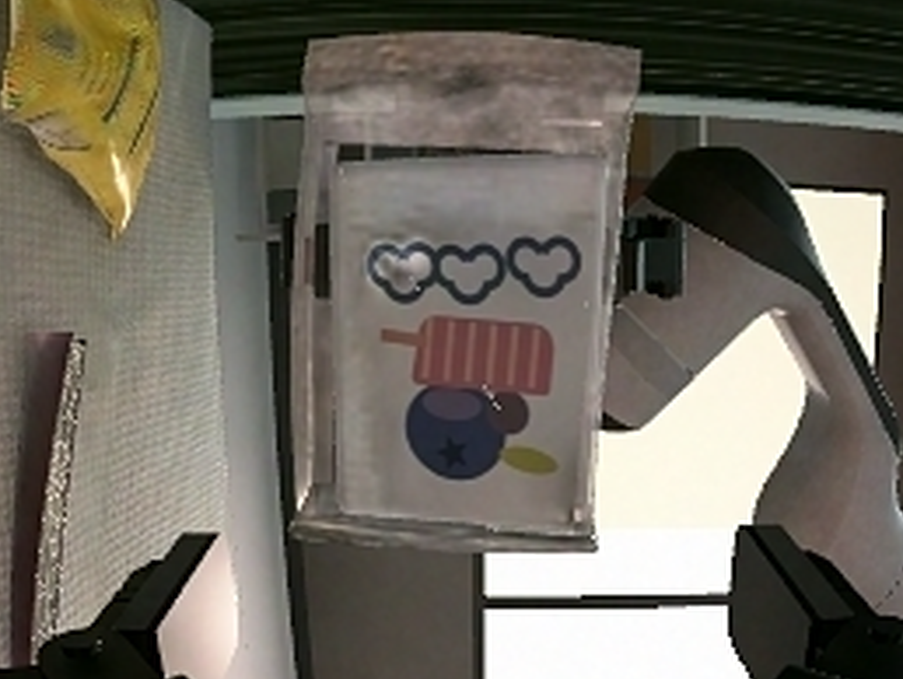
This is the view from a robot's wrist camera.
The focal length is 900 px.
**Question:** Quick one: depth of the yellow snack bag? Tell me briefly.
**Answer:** About 17 in.

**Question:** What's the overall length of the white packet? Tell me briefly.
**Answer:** 6 in, roughly.

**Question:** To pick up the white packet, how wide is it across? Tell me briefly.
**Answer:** It measures about 3 in.

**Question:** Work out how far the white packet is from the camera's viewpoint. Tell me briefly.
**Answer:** That's 10 in.

